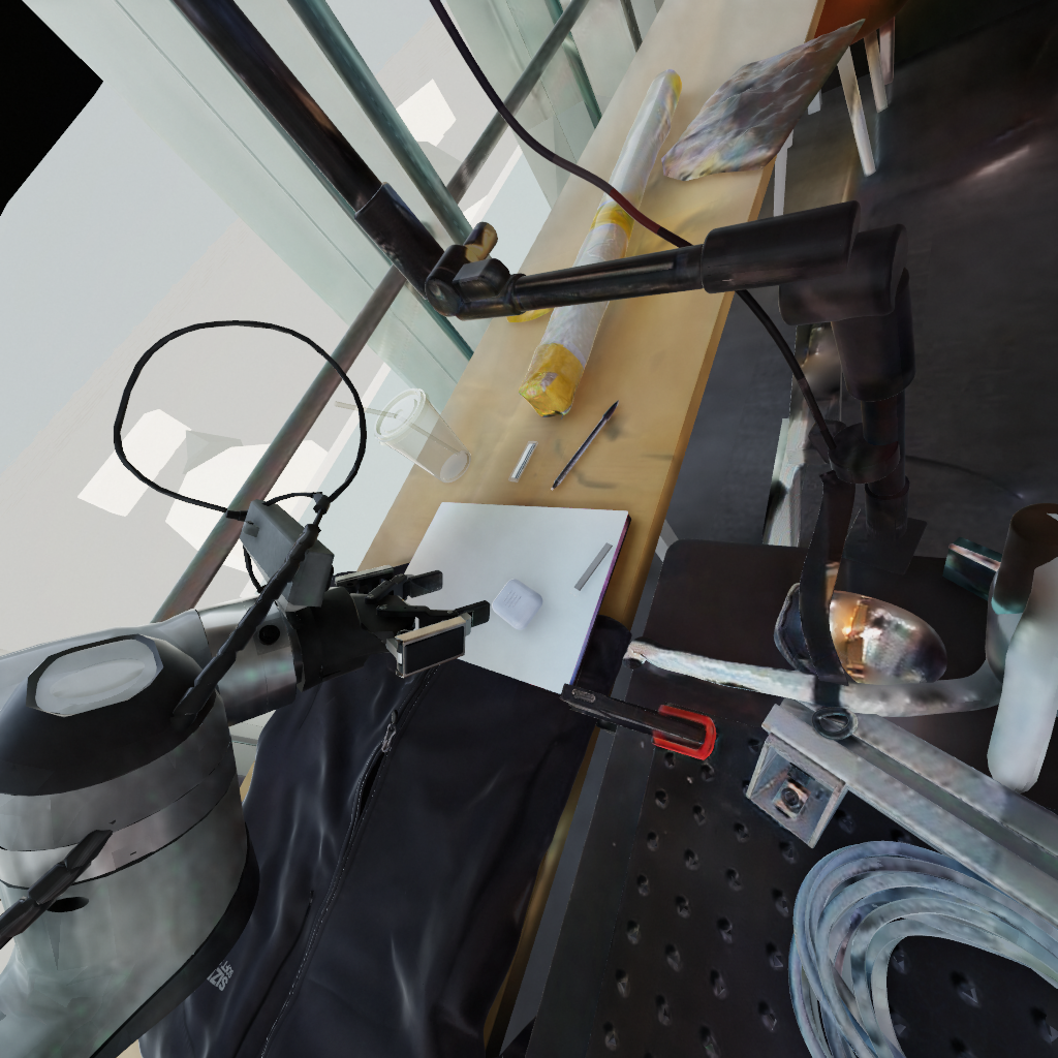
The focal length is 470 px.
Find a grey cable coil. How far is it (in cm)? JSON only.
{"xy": [833, 956], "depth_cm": 22.9}
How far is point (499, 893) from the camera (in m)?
0.366
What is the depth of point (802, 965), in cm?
23.9
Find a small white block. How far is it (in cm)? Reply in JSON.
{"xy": [526, 602], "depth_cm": 48.0}
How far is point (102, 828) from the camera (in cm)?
20.2
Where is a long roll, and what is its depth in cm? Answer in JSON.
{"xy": [559, 370], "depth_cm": 63.1}
